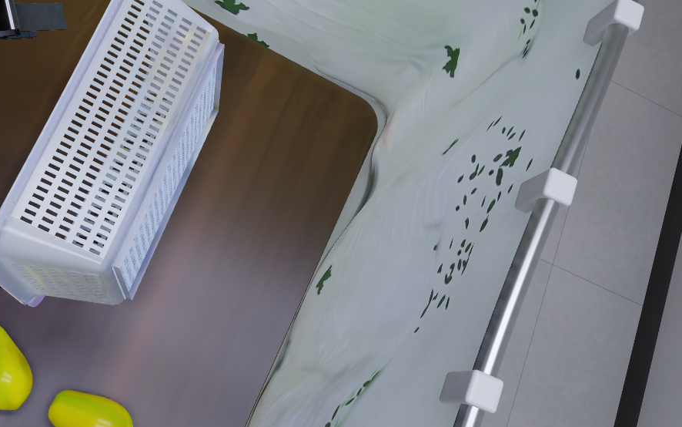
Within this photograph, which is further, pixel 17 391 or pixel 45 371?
pixel 45 371

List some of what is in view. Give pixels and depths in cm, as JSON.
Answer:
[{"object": "white plastic basket", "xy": [186, 51], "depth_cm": 76.7}, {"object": "yellow papaya", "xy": [111, 421], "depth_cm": 100.8}]

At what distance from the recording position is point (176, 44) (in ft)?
2.506

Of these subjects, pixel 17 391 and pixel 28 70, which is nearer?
pixel 17 391

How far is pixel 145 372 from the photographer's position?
3.591 ft

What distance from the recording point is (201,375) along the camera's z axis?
3.658 ft

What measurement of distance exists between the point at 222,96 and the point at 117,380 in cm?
44.4

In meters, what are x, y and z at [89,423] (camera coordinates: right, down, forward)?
(-0.317, 0.265, 1.001)

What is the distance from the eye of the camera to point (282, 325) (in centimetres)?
116.3

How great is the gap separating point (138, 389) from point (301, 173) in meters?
0.396

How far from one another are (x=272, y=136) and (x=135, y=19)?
1.590 feet

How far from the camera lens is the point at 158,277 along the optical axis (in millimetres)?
1128

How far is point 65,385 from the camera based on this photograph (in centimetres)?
106.2

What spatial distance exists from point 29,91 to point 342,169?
47.4cm

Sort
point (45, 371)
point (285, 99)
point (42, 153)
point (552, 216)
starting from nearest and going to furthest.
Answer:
point (552, 216) → point (42, 153) → point (45, 371) → point (285, 99)

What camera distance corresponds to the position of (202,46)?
2.541ft

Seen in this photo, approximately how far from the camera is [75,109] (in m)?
0.713

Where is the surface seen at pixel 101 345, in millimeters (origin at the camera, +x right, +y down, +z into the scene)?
(-329, 181, 1086)
